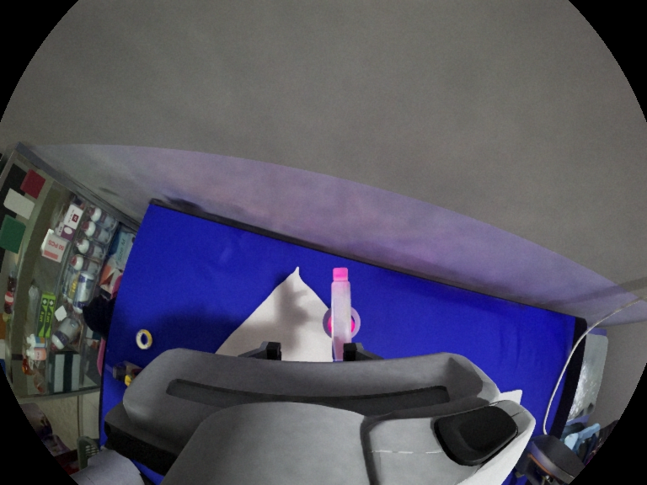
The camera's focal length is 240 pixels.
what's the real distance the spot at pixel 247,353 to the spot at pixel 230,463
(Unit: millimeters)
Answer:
128 millimeters
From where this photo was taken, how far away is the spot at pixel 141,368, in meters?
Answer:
0.345 meters
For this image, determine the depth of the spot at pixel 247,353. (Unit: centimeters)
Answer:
15.4 centimeters
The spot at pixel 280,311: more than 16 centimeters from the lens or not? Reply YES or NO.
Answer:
YES
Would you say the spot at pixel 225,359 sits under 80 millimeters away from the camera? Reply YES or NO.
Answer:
NO
